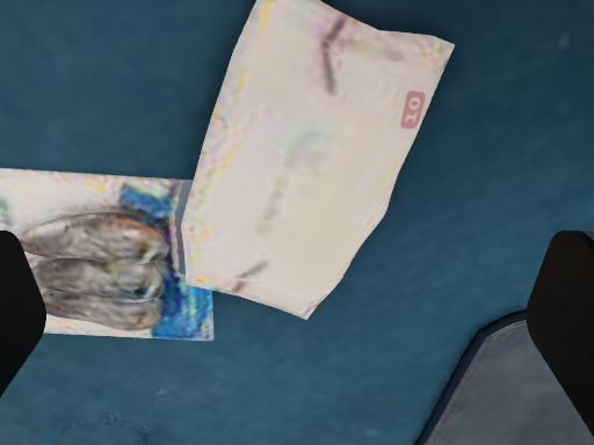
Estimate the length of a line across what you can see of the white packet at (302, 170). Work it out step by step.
True span ≈ 16.8 cm
Endpoints: (259, 302), (353, 18)
Span in the image = √((353 - 259)² + (302 - 18)²) = 299 px
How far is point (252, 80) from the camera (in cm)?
19.3
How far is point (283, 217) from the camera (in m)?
0.219
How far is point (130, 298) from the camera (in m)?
0.262
